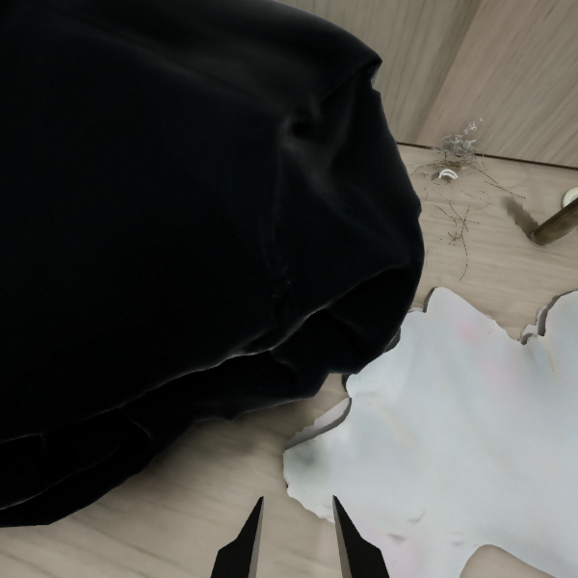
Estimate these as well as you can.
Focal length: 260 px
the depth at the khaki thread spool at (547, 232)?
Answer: approx. 0.219 m
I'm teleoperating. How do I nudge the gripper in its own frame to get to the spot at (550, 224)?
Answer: 0.212 m right, 0.158 m up, 0.084 m forward
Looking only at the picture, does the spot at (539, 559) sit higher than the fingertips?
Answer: no
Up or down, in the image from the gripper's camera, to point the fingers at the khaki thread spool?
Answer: up
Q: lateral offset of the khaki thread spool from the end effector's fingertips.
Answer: 0.213 m right
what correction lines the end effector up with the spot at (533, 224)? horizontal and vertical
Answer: 0.221 m right, 0.164 m up
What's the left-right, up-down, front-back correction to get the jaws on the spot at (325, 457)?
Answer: 0.017 m right, 0.002 m up, 0.030 m forward
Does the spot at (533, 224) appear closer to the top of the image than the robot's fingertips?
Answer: yes
